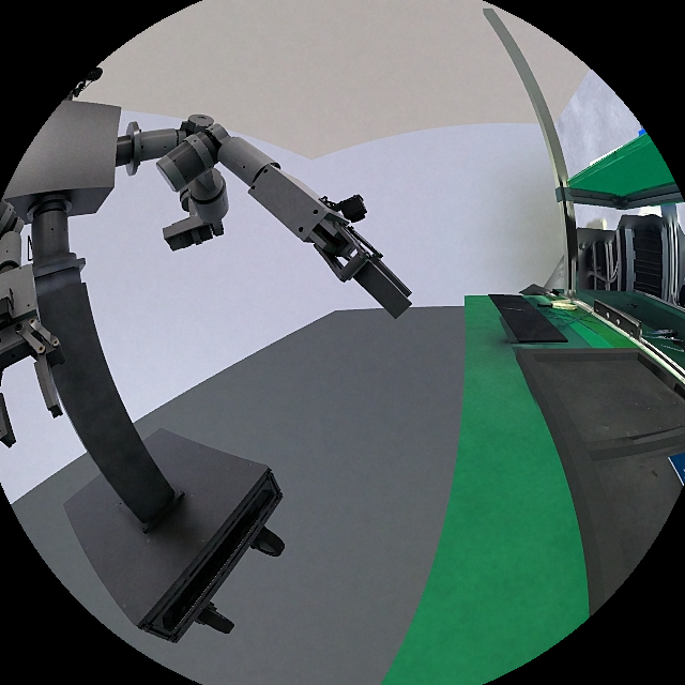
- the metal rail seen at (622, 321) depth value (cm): 28
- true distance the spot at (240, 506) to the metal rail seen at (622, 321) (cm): 93
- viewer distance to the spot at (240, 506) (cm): 50
